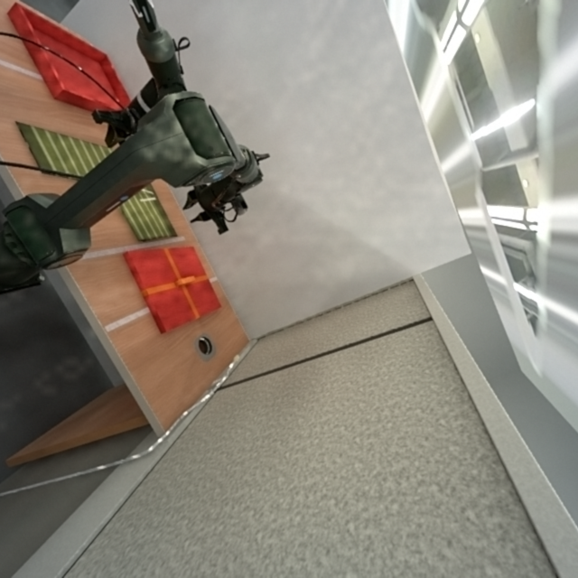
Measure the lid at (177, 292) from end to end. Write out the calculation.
True span ≈ 21.6 cm
Opposite edges: (157, 248), (190, 320)
Span in pixels = √((190 − 157)² + (320 − 248)²) = 79 px
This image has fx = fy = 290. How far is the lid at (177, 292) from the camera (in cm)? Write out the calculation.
Distance = focal length × true span / span in pixels = 290 × 21.6 / 79 = 79.3 cm
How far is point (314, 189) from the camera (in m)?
0.853
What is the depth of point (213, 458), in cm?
48.4
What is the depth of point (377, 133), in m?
0.774
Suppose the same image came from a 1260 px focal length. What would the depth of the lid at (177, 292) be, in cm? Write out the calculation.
Distance = focal length × true span / span in pixels = 1260 × 21.6 / 79 = 344.5 cm
